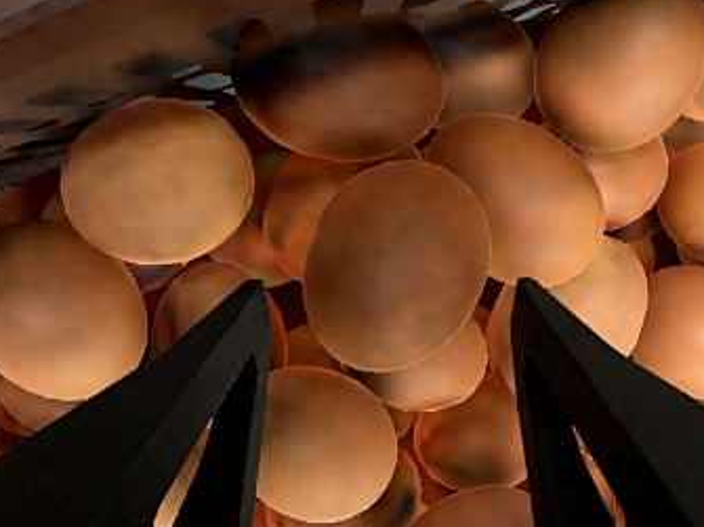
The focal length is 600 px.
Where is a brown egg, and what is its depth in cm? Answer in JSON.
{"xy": [389, 280], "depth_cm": 10.7}
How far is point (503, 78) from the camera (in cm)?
15.5
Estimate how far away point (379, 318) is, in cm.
10.8
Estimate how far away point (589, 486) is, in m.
0.094
